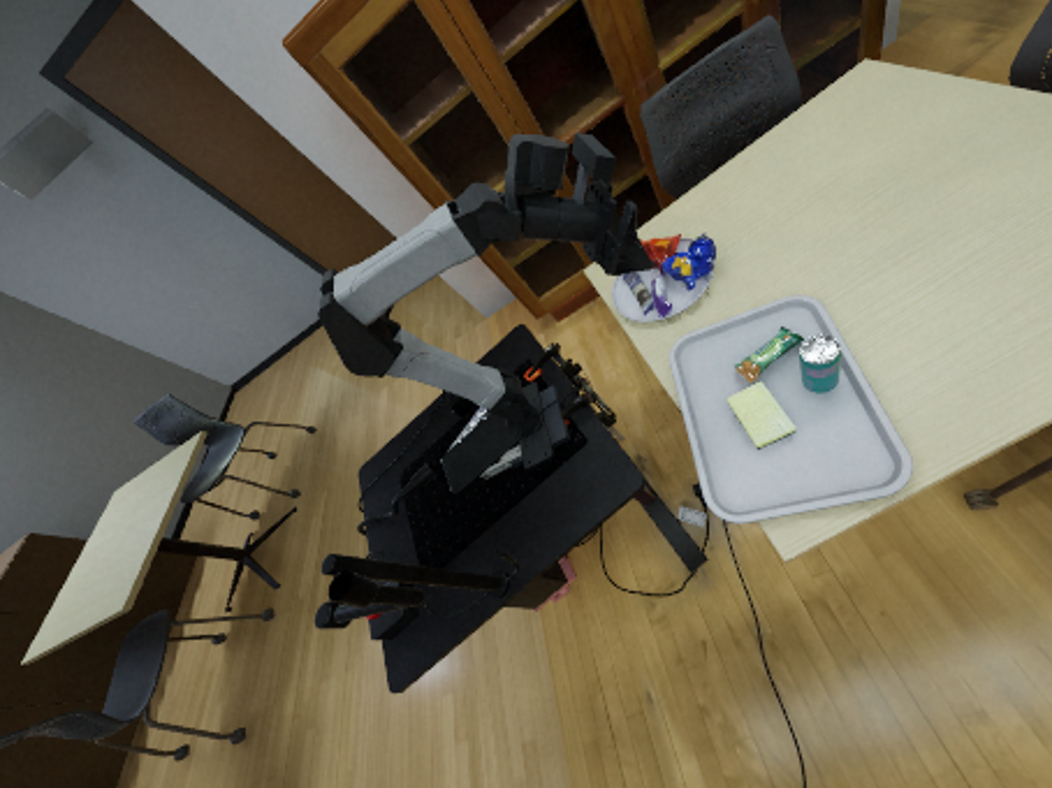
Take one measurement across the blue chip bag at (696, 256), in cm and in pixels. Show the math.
Physical size ≈ 12.2 cm
Opposite edges: (674, 279), (713, 240)
Size in pixels = sqrt((713 - 674)^2 + (279 - 240)^2) = 55 px
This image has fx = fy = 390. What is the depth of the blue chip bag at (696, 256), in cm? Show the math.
Distance from the camera = focal length * physical size / size in pixels = 390 * 12.2 / 55 = 86.5 cm
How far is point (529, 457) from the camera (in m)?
0.795
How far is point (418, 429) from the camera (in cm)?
107.8
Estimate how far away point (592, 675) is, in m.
1.315
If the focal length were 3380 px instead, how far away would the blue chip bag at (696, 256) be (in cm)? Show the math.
Distance from the camera = focal length * physical size / size in pixels = 3380 * 12.2 / 55 = 749.7 cm
